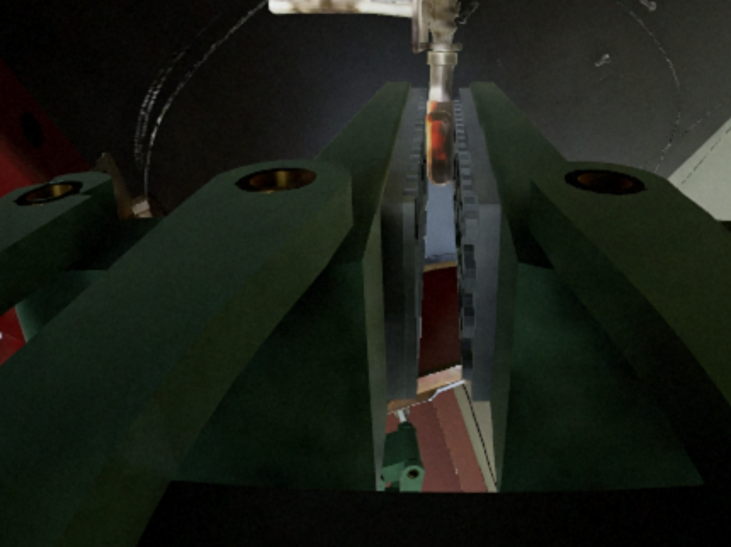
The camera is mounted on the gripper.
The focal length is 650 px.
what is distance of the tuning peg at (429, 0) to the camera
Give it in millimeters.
roughly 114 mm

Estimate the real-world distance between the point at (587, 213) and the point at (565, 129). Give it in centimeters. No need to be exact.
roughly 32 cm

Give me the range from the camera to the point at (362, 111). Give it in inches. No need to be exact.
roughly 4 in

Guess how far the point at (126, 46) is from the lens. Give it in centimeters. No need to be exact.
roughly 17 cm

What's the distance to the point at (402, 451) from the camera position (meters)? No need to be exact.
roughly 0.31 m

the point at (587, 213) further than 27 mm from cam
yes

